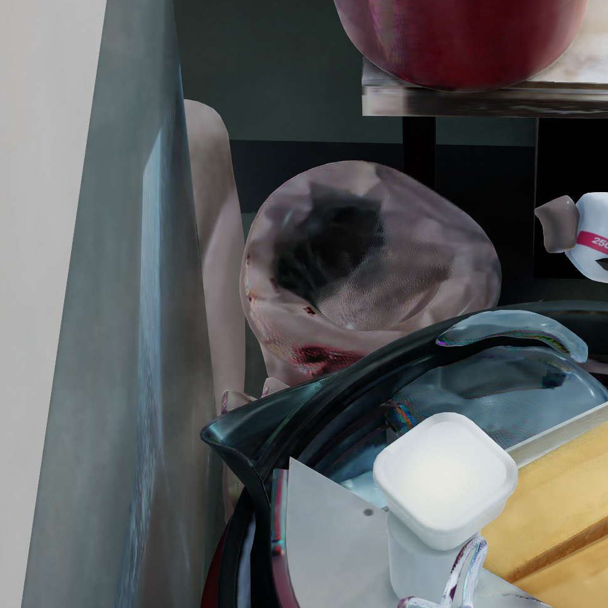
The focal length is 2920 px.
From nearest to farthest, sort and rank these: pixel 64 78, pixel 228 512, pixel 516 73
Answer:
1. pixel 64 78
2. pixel 516 73
3. pixel 228 512

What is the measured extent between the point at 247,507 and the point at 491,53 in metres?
0.58

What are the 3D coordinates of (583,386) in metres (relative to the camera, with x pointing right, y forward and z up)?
(0.330, 3.443, -0.097)

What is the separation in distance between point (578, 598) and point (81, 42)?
80.7 centimetres

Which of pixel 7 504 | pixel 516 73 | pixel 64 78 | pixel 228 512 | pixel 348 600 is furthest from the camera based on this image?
pixel 228 512

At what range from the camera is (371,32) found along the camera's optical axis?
3357 mm

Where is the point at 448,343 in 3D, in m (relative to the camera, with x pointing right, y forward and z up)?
(0.168, 3.397, -0.046)

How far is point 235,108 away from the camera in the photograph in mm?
4585

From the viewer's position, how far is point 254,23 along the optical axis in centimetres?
469.6

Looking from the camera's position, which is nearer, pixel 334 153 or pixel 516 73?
pixel 516 73

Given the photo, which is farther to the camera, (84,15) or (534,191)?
(534,191)

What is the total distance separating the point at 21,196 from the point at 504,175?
7.124 feet

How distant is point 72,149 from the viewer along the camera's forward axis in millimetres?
2653

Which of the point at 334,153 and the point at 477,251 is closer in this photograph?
the point at 477,251

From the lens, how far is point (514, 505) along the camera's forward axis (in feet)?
10.16

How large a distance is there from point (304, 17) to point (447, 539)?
6.428ft

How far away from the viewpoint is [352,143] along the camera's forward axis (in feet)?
14.87

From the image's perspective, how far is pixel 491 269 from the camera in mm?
4090

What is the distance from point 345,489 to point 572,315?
0.48m

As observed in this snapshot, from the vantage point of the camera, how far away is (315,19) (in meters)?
4.70

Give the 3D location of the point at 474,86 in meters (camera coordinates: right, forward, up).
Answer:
(0.197, 3.381, 0.251)

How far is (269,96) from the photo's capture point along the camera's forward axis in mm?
4598

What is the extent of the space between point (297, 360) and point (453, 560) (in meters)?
1.13
